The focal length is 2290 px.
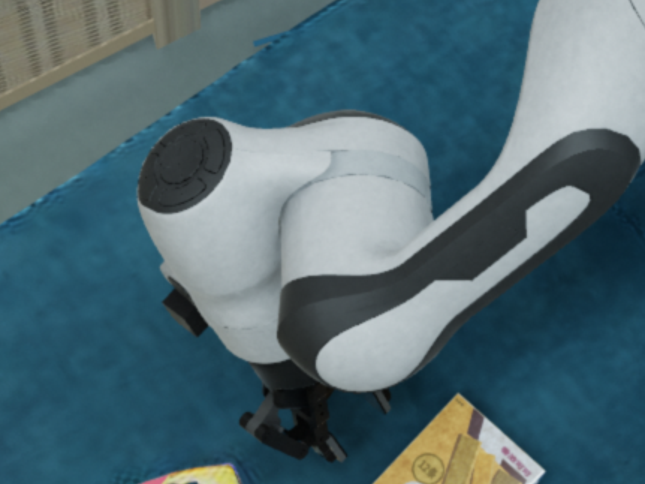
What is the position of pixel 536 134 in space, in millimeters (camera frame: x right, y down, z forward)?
(121, -61, 1292)

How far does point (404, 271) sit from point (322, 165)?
0.354ft

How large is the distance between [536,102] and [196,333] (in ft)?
1.272

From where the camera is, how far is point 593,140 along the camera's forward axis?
1280 mm

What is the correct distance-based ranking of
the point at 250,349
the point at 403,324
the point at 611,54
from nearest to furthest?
the point at 611,54 < the point at 403,324 < the point at 250,349

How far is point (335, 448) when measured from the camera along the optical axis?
1657mm

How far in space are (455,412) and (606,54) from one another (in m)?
0.504

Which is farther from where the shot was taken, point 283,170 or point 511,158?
point 283,170

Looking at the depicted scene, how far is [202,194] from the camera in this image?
1.395m

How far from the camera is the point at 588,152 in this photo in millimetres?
1280

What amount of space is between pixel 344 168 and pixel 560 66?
0.586 feet

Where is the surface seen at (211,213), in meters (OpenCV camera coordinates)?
(-0.068, -0.017, 1.400)

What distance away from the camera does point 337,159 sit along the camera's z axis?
55.64 inches

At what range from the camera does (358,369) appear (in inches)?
54.08

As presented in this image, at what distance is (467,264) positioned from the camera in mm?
1328

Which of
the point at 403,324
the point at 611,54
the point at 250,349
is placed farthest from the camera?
the point at 250,349

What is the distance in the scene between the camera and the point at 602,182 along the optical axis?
4.249 feet

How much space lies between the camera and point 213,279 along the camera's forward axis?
1.444 m

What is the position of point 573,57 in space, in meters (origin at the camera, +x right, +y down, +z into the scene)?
(0.141, -0.103, 1.281)

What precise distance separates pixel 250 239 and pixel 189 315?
0.164 m

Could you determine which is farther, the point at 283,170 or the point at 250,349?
the point at 250,349

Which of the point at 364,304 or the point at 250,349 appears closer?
the point at 364,304

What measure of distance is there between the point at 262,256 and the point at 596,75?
27.2 cm
